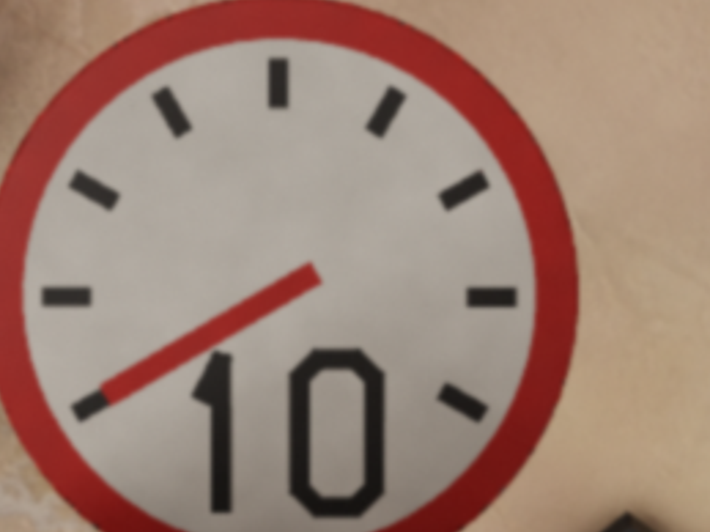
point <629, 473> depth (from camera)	16 in.
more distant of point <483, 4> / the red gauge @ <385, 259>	Point <483, 4>.
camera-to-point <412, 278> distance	5 in.
